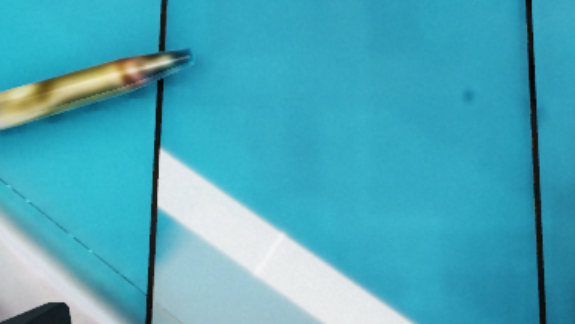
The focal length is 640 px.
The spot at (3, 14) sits 0.131 metres from the camera.
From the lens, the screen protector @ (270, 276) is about 0.119 metres away.
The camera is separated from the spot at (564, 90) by 0.117 metres.
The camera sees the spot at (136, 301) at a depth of 0.124 metres.
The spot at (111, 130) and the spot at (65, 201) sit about 0.015 metres from each other.
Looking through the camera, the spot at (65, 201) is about 0.127 metres away.
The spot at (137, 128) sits 0.126 metres from the camera.
